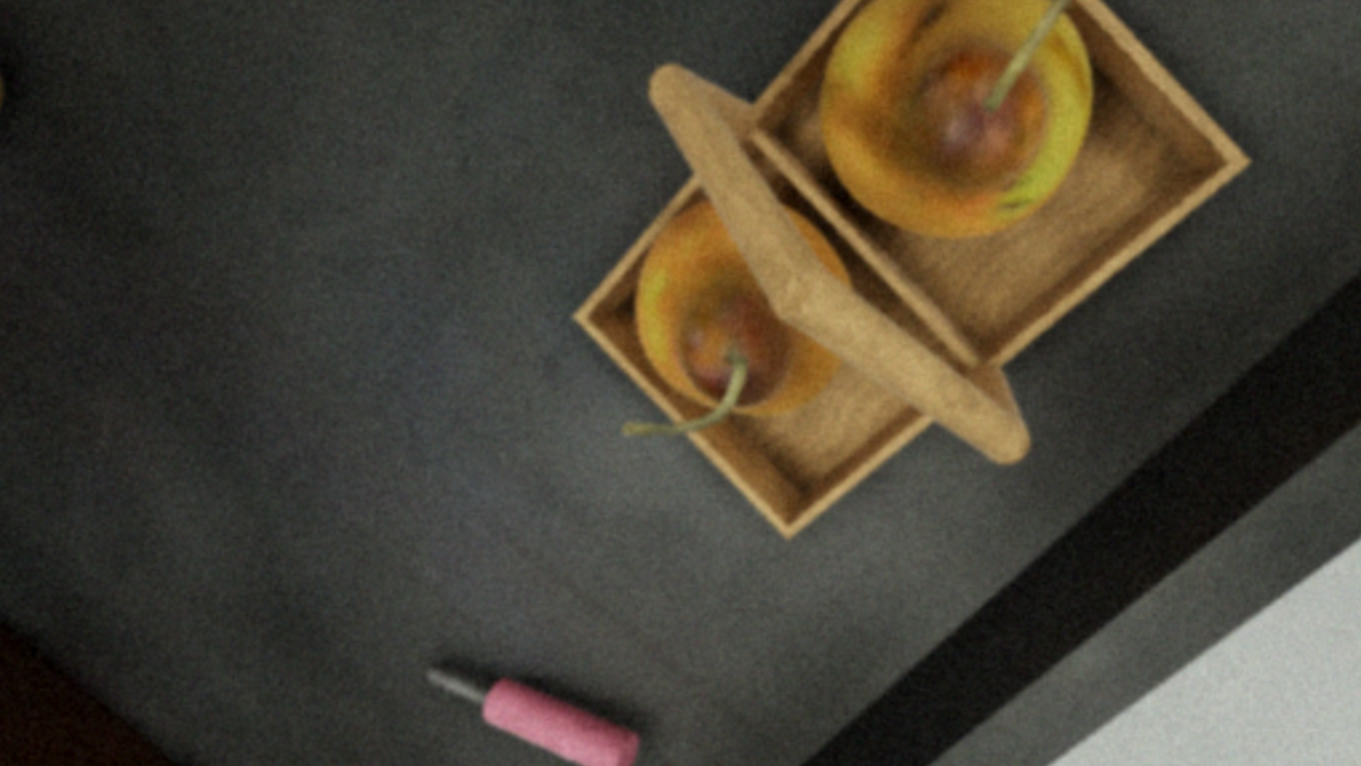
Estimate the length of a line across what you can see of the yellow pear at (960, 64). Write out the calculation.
Actual size ≈ 7.1 cm
Edge pixels: (841, 36), (1091, 96)
Apparent size = √((1091 − 841)² + (96 − 36)²) = 257 px
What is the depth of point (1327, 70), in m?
0.228
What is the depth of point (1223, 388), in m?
0.261
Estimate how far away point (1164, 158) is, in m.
0.242
